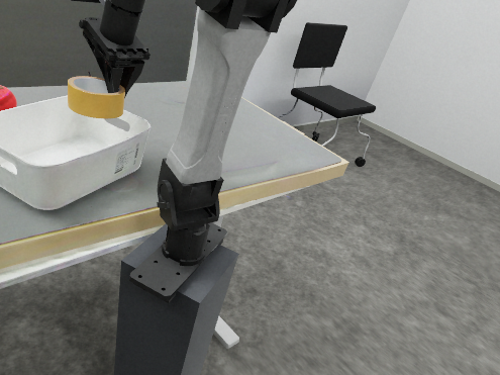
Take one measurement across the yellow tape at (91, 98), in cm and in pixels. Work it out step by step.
Physical size ~ 9.2 cm
Edges: (67, 94), (124, 100)
Size in the image = sqrt((124 - 67)**2 + (100 - 94)**2) = 57 px
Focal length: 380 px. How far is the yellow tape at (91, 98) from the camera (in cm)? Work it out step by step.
Depth = focal length * physical size / size in the image = 380 * 9.2 / 57 = 61.3 cm
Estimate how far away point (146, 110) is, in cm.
105.0
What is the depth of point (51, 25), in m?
1.575
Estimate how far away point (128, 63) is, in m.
0.629
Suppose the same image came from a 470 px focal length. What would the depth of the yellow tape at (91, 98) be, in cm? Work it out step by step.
Depth = focal length * physical size / size in the image = 470 * 9.2 / 57 = 75.9 cm
